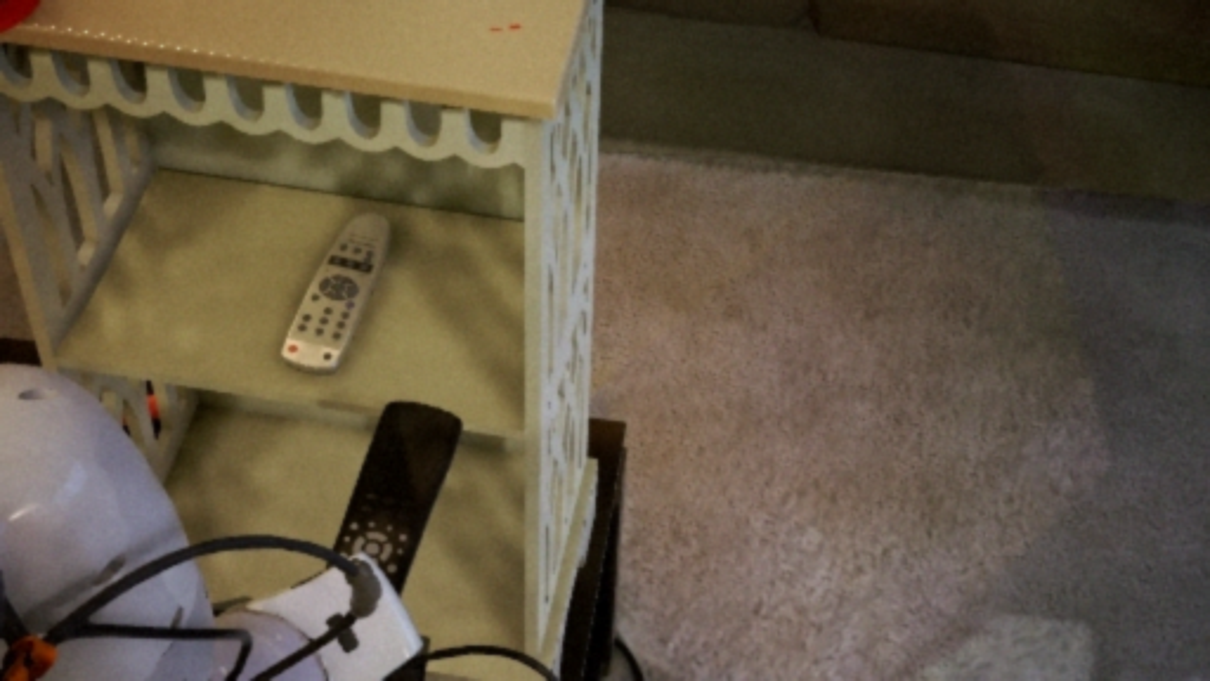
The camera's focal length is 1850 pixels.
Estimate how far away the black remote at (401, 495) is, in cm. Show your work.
Physical size ≈ 5.6 cm
Edges: (357, 479), (434, 508)
Size in the image = √((434 − 357)² + (508 − 479)²) = 82 px
Depth = focal length × physical size ÷ size in the image = 1850 × 5.6 ÷ 82 = 126.3 cm
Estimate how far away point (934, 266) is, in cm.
264.4
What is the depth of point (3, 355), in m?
1.96
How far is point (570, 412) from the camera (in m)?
1.58
